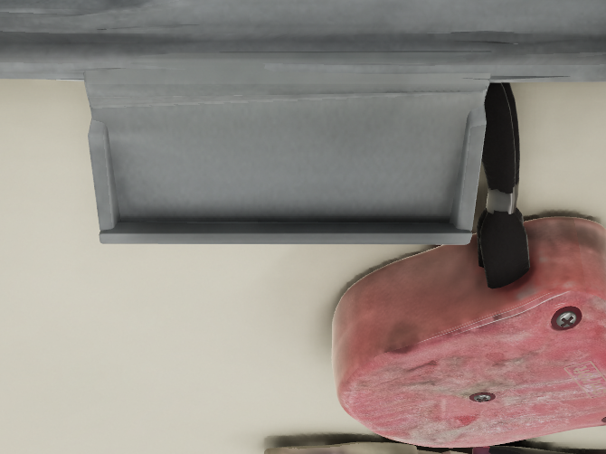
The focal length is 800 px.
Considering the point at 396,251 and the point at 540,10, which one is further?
the point at 396,251

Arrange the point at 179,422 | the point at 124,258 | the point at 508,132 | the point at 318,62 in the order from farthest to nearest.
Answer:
the point at 179,422
the point at 124,258
the point at 508,132
the point at 318,62

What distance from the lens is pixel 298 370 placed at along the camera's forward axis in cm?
18.4

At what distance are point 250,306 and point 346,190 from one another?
3.10 inches

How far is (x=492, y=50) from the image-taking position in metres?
0.075

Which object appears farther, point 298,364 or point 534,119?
point 298,364

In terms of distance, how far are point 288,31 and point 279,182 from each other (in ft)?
0.052

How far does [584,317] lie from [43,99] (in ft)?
0.292

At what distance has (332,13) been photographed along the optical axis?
0.074 m

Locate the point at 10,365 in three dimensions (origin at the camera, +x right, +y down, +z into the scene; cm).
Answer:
(-6.6, 3.1, 17.8)

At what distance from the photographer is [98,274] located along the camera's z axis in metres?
0.148

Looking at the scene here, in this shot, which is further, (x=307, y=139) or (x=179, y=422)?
(x=179, y=422)

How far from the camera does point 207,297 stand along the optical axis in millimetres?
156

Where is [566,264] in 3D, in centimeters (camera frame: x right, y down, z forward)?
(4.2, 0.6, 12.9)

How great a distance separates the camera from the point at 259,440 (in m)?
0.220

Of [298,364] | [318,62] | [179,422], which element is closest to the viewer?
[318,62]

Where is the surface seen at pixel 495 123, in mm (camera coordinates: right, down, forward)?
(26, -14, 109)

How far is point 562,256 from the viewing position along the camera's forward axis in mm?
130

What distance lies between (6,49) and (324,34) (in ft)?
0.096

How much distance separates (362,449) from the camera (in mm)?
212

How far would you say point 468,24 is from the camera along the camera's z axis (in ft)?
0.247

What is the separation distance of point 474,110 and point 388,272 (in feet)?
0.228
